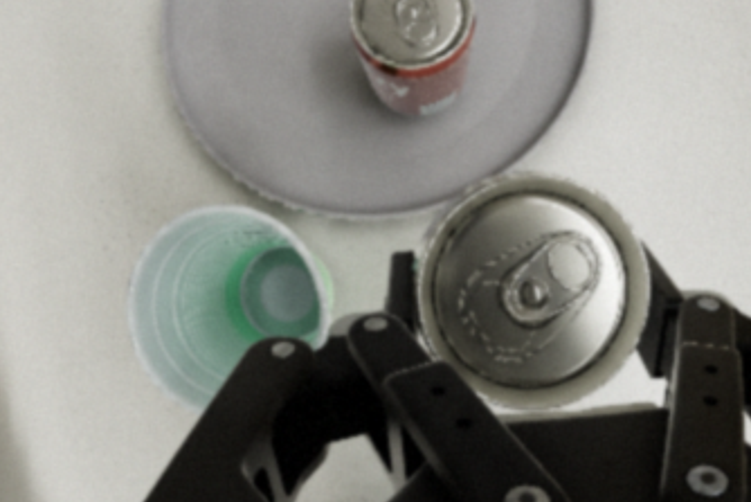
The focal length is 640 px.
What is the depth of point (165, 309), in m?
0.28
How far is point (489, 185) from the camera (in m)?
0.14
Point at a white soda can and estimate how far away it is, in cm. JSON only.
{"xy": [554, 282], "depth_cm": 14.3}
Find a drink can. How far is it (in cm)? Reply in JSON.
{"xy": [410, 50], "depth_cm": 26.0}
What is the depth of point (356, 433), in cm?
12.7
